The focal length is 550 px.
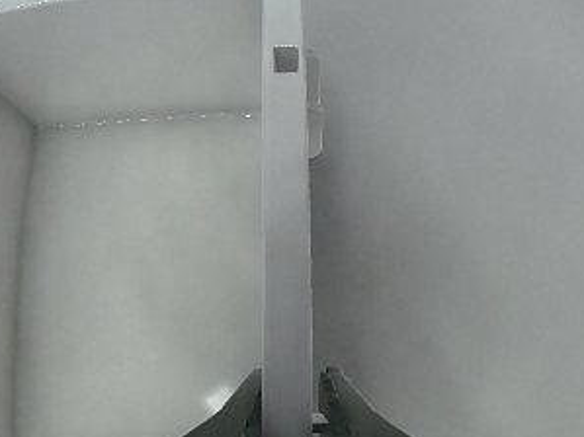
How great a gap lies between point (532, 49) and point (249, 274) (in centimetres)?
16.5

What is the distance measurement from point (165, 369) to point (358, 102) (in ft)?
0.432

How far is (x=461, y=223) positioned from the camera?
212mm

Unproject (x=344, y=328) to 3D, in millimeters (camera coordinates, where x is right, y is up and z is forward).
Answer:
(20, -42, 205)

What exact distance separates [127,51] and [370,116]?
0.347 ft

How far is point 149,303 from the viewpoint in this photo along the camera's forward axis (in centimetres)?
18.4

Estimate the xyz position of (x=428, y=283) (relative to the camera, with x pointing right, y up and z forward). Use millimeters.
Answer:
(53, -25, 208)

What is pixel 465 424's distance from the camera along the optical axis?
19.5 cm

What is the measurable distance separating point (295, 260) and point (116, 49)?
94mm

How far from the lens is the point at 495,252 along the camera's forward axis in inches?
8.23

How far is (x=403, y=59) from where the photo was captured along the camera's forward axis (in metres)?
0.229

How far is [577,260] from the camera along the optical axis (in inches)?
8.14

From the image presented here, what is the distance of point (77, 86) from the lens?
0.176 m

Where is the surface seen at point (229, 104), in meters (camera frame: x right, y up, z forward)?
(-0.022, 0.042, 0.195)

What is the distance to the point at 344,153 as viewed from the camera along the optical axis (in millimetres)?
220

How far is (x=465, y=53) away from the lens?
22.8cm
